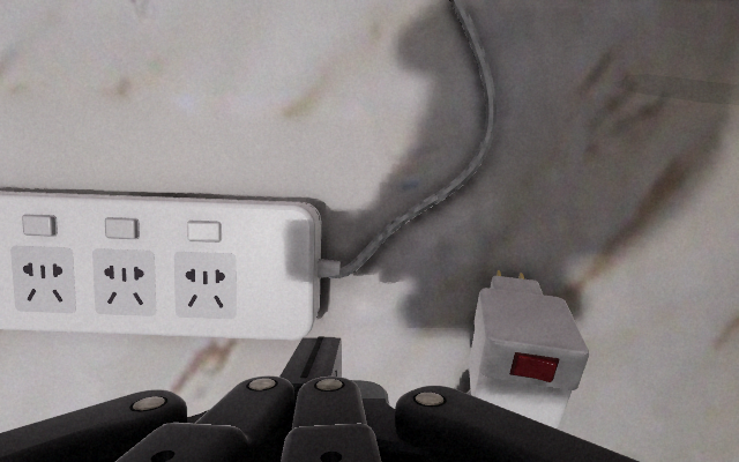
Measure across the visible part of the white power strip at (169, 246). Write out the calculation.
True size ≈ 7.3 cm
Endpoints: (166, 335), (171, 197)
Apparent size = √((171 − 166)² + (335 − 197)²) = 138 px
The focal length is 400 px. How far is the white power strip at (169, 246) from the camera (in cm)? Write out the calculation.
Depth = focal length × true size ÷ apparent size = 400 × 7.3 ÷ 138 = 21.2 cm
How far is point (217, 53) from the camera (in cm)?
22.1
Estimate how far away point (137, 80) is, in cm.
22.3
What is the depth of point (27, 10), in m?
0.219
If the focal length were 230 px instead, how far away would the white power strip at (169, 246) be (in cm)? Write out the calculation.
Depth = focal length × true size ÷ apparent size = 230 × 7.3 ÷ 138 = 12.2 cm
